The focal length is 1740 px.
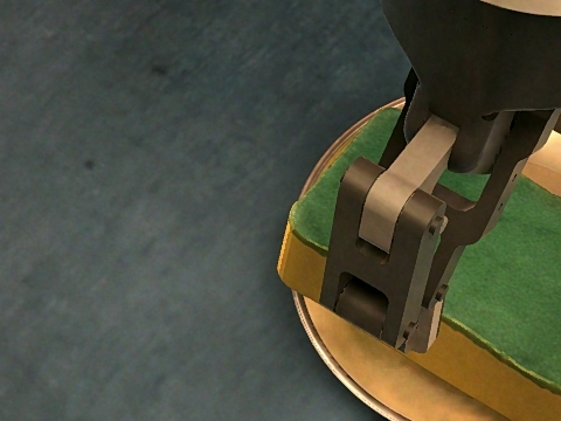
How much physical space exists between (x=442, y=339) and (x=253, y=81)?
13.8 cm

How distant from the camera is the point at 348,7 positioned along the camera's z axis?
642 millimetres

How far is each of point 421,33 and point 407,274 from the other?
0.062m

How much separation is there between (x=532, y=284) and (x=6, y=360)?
0.564 ft

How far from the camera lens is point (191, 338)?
1.878 ft

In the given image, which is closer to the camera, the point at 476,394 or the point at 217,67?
the point at 476,394

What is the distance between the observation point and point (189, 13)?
25.20 inches

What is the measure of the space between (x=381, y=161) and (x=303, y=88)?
6.32 inches

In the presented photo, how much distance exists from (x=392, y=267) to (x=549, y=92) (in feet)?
0.197

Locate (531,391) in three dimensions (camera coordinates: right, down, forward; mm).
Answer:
(76, 55, 524)

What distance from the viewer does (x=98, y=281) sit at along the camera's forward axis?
0.583 meters

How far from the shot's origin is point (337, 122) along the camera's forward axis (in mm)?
616

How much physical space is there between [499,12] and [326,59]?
0.244 metres

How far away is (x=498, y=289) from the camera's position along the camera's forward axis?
0.536 metres

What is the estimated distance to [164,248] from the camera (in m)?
0.590

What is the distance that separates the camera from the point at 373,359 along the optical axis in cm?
56.6

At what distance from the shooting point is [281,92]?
2.042 ft

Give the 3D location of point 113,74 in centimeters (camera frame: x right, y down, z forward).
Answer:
(-6.0, -4.9, 62.6)

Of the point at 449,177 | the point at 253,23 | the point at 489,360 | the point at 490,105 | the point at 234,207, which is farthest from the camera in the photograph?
the point at 253,23

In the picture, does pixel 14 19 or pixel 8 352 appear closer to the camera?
pixel 8 352

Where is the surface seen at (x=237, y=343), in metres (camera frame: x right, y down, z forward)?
(-0.014, 0.044, 0.572)

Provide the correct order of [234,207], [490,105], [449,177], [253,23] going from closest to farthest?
[490,105]
[449,177]
[234,207]
[253,23]
